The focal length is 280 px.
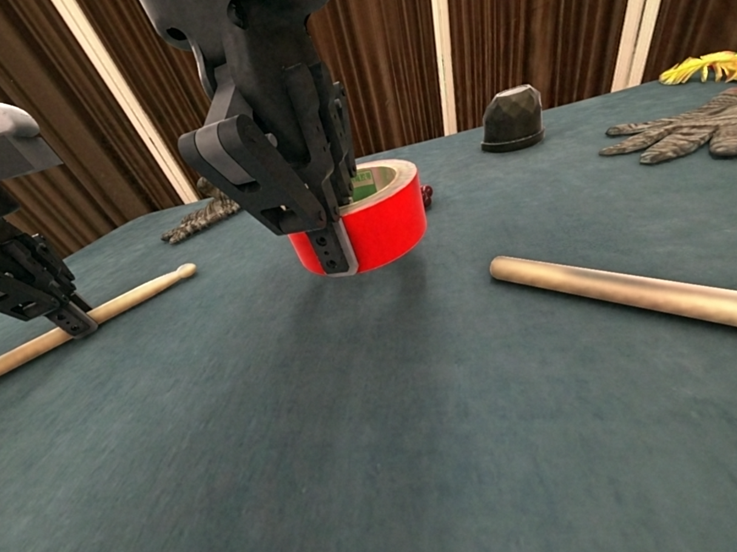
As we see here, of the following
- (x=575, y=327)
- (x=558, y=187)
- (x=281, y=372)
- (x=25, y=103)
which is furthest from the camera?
(x=25, y=103)

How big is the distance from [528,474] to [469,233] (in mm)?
189

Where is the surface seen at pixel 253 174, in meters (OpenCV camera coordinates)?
(-0.040, -0.036, 0.097)

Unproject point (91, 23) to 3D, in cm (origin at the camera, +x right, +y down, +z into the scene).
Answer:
(-70.4, -64.3, 68.7)

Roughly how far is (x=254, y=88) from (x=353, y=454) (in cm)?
15.9

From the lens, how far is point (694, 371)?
0.409 ft

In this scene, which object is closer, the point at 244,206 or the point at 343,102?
the point at 244,206

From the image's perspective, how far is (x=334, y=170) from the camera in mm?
160

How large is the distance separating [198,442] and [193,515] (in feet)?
0.12

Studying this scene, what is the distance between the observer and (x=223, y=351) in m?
0.22

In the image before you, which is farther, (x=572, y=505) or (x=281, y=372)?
(x=281, y=372)

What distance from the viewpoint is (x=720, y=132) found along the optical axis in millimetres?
263

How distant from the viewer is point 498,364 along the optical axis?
15.1 centimetres

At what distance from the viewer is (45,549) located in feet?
0.45

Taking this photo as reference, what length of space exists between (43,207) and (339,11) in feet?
3.17

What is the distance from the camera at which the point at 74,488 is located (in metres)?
0.16

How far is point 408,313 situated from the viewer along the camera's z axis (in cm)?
19.8
